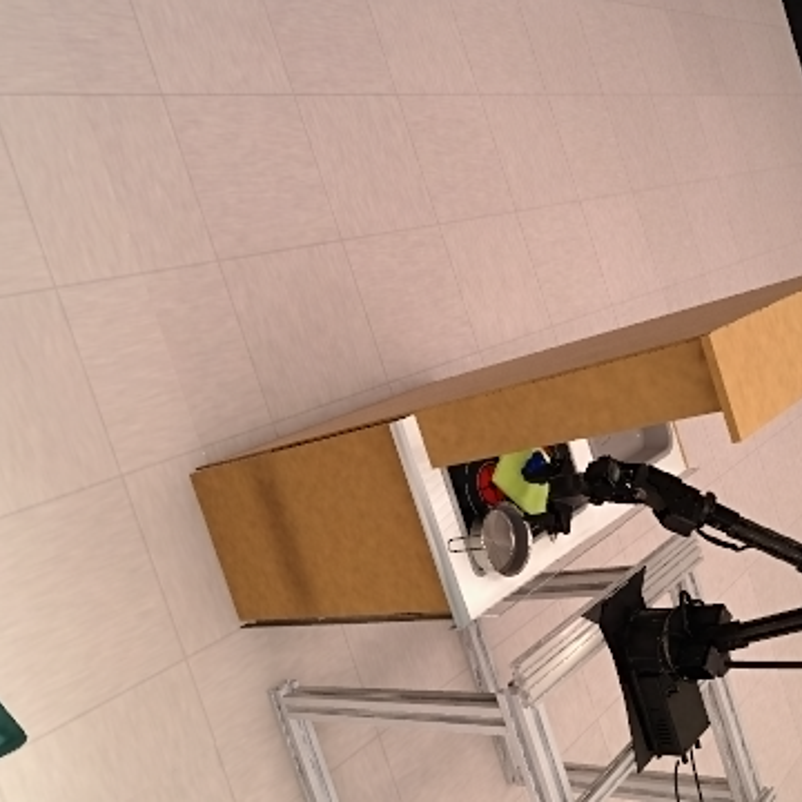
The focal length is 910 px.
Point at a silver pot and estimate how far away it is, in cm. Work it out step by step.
Location: (495, 533)
Endpoints: (497, 574), (505, 501)
Apparent span = sqrt((505 - 497)^2 + (574 - 501)^2) = 73 px
True span: about 9.7 cm
Distance from the camera = focal length * true span / apparent span = 910 * 9.7 / 73 = 120.9 cm
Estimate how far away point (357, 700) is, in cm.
136.8
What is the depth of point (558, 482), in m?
1.102
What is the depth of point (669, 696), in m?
1.245
